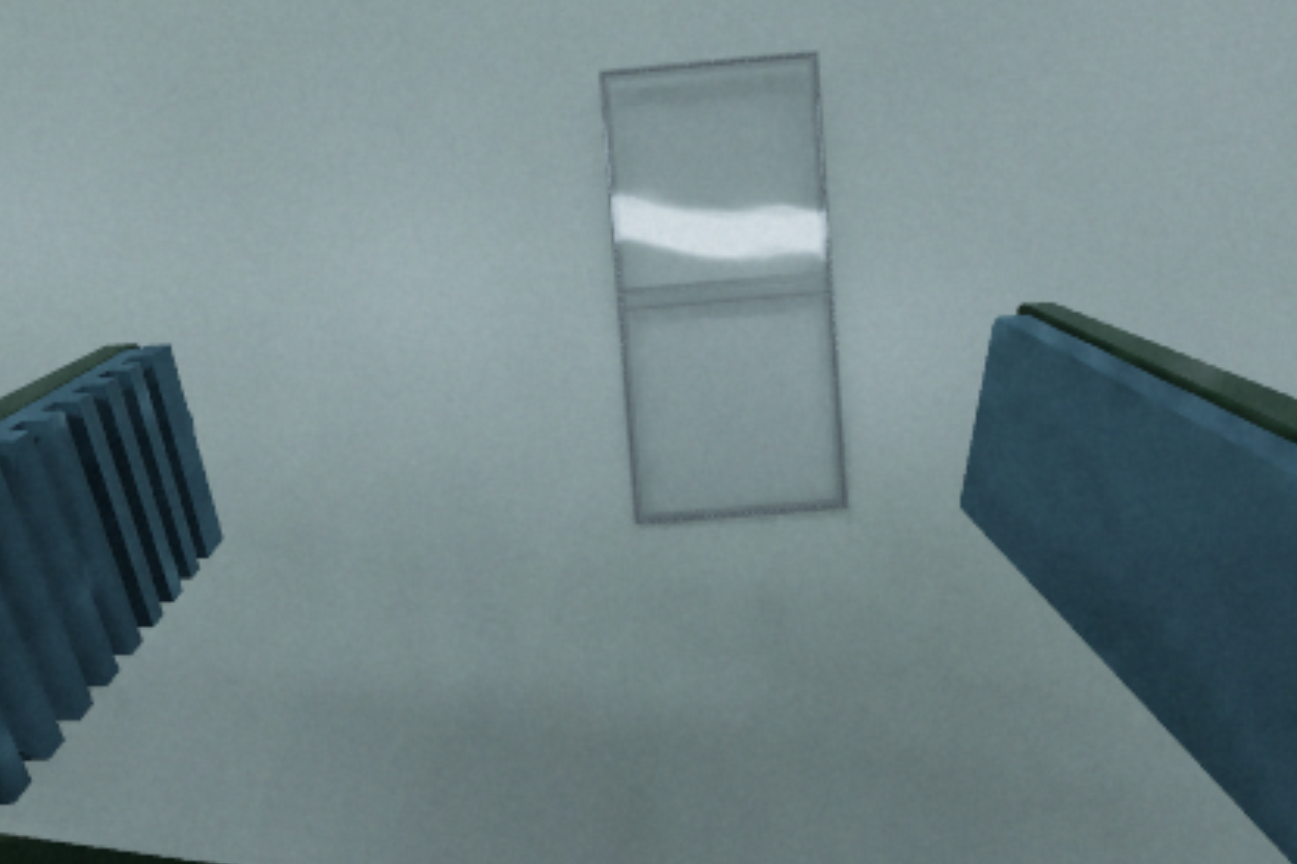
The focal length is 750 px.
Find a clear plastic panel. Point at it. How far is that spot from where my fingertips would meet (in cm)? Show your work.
Where the fingertips would meet: pixel (576, 432), depth ≈ 8.2 cm
Clear plastic panel: pixel (699, 176), depth ≈ 17.5 cm
Ahead = object depth - fingertip depth = 17.5 - 8.2 = 9.3 cm
Right of the fingertips ≈ 3.0 cm
Down from the fingertips ≈ -5.9 cm
Distance = sqrt(ahead^2 + right^2 + down^2) = sqrt(9.3^2 + 3.0^2 + (-5.9)^2) = 11.4 cm
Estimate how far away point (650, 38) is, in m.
0.182
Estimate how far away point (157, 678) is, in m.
0.183
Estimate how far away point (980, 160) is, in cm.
18.0
